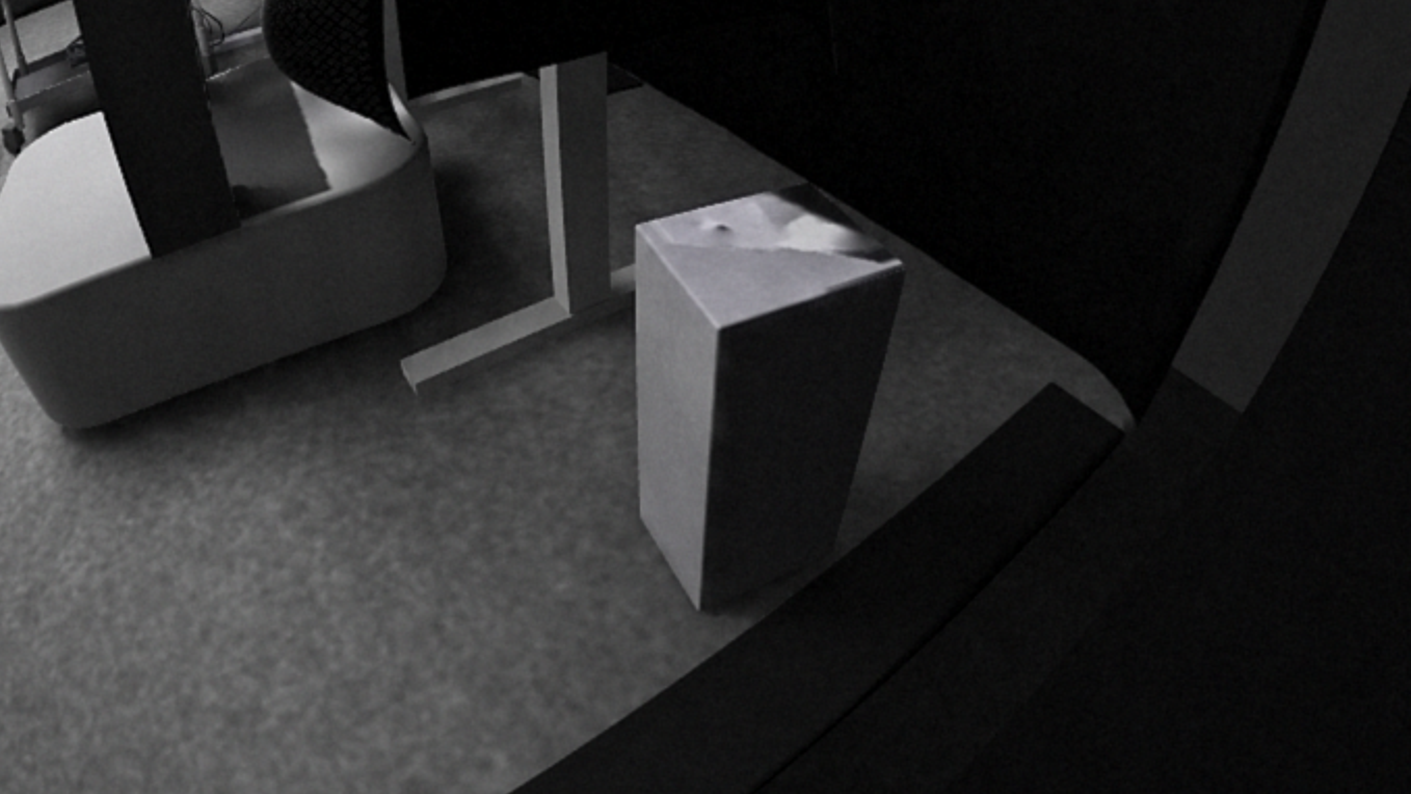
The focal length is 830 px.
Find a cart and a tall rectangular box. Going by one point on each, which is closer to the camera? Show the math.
Cart: at (67, 67), depth ≈ 184.4 cm
Tall rectangular box: at (786, 352), depth ≈ 73.5 cm
Depths: 73.5 < 184.4
Closer to the camera: tall rectangular box
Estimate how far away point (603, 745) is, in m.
0.799
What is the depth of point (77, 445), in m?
1.013
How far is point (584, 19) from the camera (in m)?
0.909
